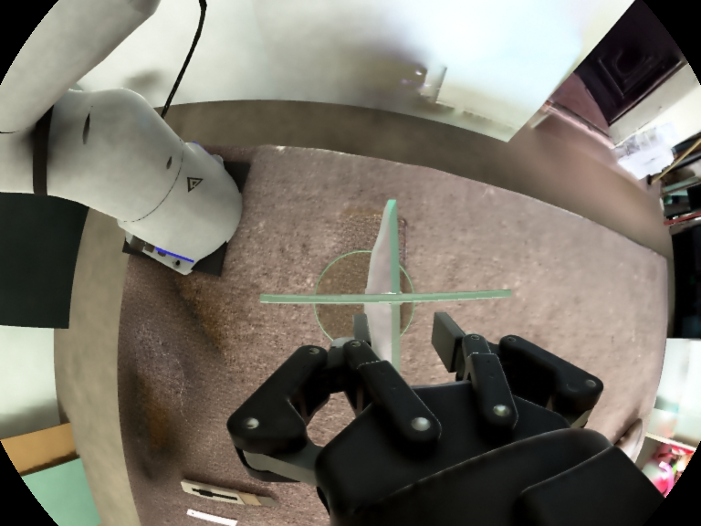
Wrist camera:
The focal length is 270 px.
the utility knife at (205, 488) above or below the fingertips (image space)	below
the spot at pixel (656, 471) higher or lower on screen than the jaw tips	lower
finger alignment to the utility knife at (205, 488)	0.262 m left; 0.336 m down
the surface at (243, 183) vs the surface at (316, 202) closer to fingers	the surface at (316, 202)
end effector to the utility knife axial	0.052 m
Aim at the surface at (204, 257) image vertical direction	up
